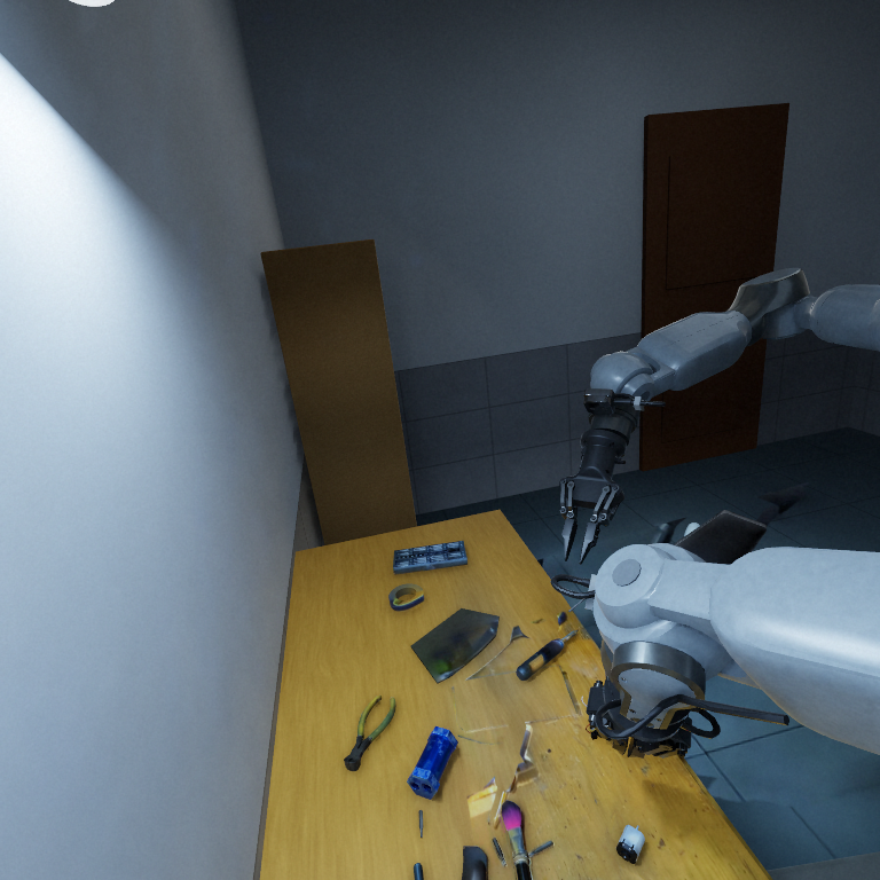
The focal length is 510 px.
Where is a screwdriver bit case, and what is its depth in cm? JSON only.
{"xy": [425, 556], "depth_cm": 104.7}
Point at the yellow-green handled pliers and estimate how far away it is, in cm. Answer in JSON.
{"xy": [353, 760], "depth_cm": 63.4}
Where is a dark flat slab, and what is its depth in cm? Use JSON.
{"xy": [460, 631], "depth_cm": 84.2}
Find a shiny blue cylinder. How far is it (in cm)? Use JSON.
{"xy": [433, 768], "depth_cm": 59.5}
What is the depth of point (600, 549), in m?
2.563
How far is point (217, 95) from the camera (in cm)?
122.2
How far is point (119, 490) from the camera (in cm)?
38.3
